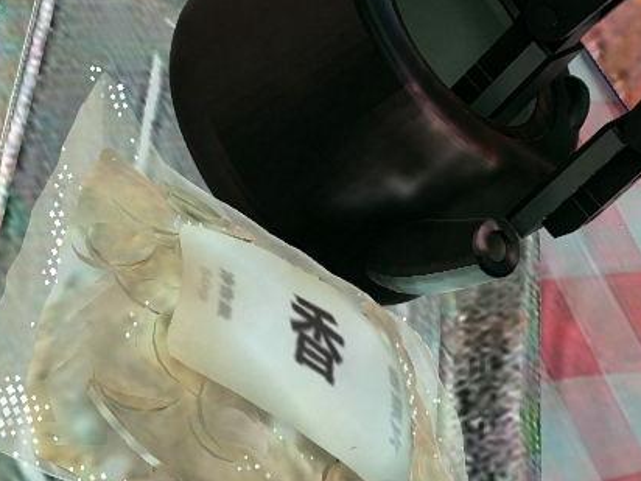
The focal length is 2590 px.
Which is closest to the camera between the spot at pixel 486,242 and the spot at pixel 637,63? the spot at pixel 486,242
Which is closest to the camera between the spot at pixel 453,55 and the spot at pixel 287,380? the spot at pixel 287,380
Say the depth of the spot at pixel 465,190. 60.8 cm
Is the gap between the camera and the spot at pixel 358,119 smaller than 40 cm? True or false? false
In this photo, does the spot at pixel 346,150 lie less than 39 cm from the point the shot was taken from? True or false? false
